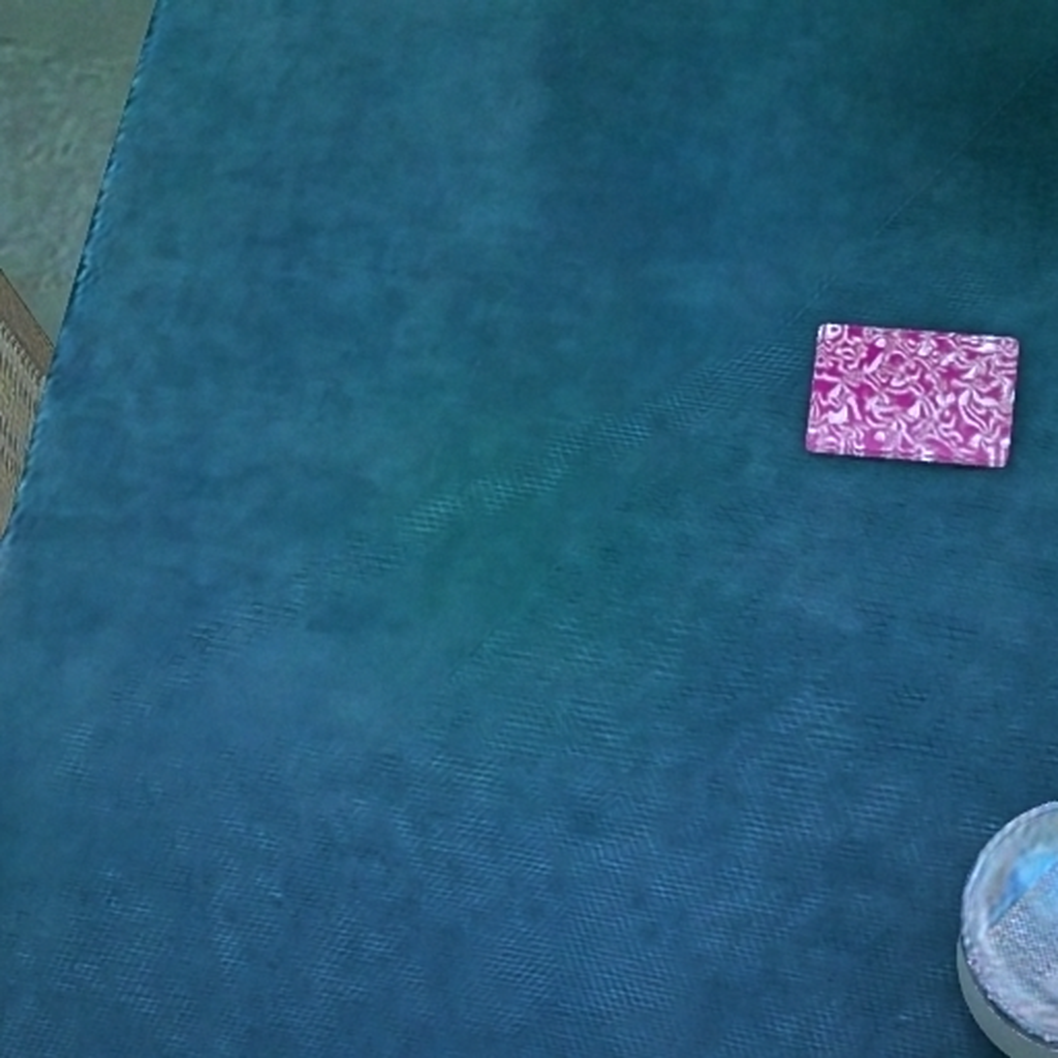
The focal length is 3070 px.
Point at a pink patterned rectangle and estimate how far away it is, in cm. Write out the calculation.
Position in the image: (972, 414)
Edges: (812, 383), (1014, 399)
Span in the image = √((1014 − 812)² + (399 − 383)²) = 203 px
True span ≈ 8.7 cm
Distance from the camera = focal length × true span ÷ span in the image = 3070 × 8.7 ÷ 203 = 131.6 cm
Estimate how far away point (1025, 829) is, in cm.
120.2
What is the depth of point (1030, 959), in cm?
118.3
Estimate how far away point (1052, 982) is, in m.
1.179
